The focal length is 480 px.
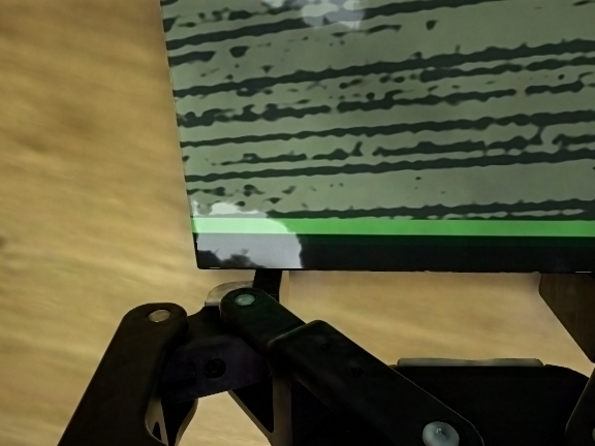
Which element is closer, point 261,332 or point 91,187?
point 261,332

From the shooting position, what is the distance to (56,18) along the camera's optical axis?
13.6 centimetres

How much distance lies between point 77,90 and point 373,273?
0.350ft

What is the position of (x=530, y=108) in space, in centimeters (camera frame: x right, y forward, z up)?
(5.3, 10.7, 2.6)

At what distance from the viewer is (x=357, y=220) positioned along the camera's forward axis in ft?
0.402

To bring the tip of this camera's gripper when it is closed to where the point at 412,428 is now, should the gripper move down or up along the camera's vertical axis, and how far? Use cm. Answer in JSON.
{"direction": "down", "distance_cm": 2.3}

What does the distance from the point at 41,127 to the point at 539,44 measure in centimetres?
13.8

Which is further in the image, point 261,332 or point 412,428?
point 261,332

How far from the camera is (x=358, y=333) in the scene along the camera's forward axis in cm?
17.4

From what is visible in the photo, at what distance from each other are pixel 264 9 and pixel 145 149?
0.066 metres

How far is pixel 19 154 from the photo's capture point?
15.4 centimetres

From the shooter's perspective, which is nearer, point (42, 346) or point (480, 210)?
point (480, 210)

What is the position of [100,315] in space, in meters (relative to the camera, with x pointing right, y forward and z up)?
(-0.070, 0.179, -0.033)

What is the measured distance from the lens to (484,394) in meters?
0.087

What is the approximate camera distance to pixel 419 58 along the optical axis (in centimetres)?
10.4

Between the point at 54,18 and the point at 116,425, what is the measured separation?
0.111m

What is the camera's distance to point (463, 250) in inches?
4.86

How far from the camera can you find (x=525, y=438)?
0.078 meters

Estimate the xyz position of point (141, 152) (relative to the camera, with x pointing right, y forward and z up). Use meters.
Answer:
(-0.048, 0.151, 0.022)

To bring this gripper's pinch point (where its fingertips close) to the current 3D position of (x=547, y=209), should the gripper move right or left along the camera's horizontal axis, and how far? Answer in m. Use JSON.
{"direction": "right", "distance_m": 0.022}

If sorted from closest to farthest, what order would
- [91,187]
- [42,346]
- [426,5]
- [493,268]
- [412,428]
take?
[412,428]
[426,5]
[493,268]
[91,187]
[42,346]

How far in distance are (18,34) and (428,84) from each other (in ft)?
0.371

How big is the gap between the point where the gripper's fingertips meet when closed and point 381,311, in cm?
2.5

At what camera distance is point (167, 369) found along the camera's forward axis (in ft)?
0.360

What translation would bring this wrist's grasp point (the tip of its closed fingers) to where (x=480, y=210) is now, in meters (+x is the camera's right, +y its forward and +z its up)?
(0.006, -0.051, 0.011)

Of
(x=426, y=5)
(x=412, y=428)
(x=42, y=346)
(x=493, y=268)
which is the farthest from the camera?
(x=42, y=346)

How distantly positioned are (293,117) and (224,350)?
56 millimetres
